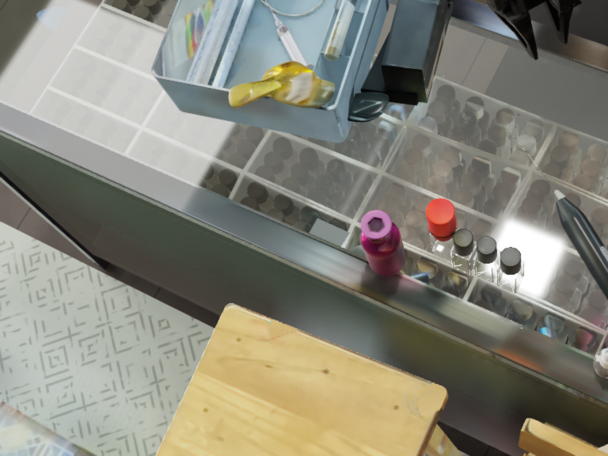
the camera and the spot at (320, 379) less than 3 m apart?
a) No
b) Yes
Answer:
b
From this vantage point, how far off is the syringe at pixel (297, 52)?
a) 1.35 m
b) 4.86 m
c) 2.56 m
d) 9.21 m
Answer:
a
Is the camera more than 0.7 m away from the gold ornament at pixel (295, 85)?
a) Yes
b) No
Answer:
a
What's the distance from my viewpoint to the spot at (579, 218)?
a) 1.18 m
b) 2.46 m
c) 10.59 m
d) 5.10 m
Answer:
a
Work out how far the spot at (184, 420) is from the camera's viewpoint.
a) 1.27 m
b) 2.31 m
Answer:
a
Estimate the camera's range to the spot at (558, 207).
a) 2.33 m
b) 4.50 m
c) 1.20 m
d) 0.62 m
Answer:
c
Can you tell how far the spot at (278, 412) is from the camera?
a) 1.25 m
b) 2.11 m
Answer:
a
